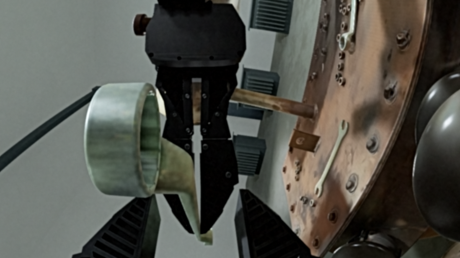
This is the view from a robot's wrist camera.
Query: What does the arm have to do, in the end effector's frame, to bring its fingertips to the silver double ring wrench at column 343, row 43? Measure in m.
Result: Right by 0.249 meters, then up by 0.035 meters, then forward by 0.285 meters.
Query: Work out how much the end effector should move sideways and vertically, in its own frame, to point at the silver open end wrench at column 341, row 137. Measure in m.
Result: Right by 0.232 meters, then down by 0.103 meters.
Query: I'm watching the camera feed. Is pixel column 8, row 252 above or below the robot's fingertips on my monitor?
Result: Below.
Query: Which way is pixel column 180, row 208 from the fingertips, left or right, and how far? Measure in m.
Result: Left by 0.014 meters.
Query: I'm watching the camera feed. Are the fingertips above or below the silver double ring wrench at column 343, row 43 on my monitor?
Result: Below.
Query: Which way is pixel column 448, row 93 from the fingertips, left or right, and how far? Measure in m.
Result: Right by 0.250 meters.
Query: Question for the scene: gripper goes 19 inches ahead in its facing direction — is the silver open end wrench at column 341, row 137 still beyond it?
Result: No.
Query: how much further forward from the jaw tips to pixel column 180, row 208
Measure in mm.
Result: Approximately 34 millimeters.
